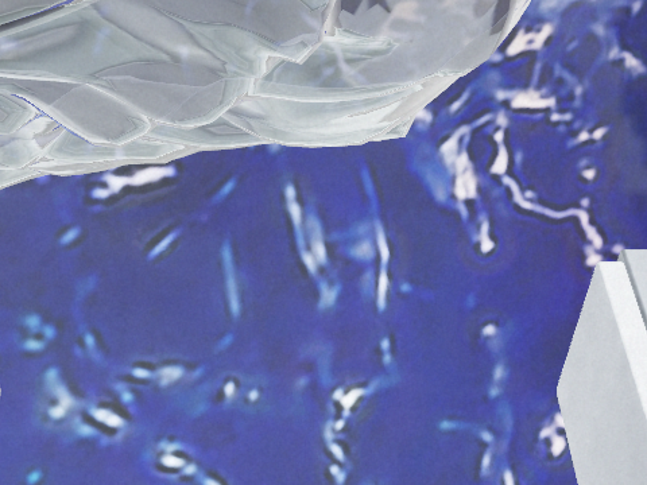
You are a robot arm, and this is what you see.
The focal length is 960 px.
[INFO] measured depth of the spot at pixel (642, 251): 4.6 in
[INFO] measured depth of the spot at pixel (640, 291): 4.5 in
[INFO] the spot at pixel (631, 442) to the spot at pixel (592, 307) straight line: 0.8 in
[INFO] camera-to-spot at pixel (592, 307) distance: 4.7 in
